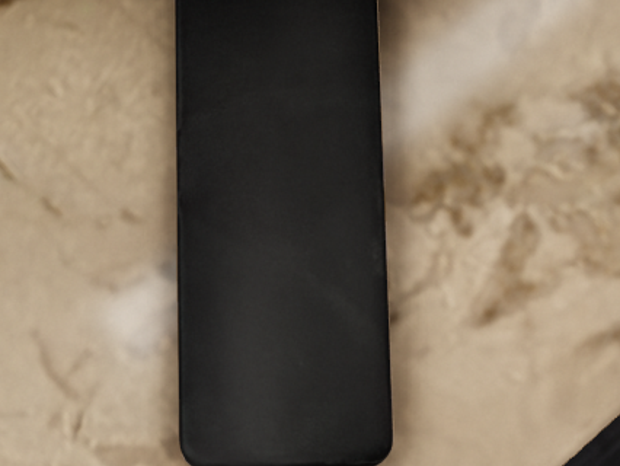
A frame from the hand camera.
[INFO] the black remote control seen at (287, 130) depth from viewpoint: 23.7 cm.
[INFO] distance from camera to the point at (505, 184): 25.1 cm.
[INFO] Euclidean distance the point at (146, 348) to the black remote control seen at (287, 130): 4.9 cm.
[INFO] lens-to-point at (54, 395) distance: 24.1 cm.
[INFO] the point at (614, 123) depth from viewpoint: 25.3 cm.
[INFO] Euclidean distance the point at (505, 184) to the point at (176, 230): 6.4 cm.
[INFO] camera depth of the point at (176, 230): 23.6 cm.
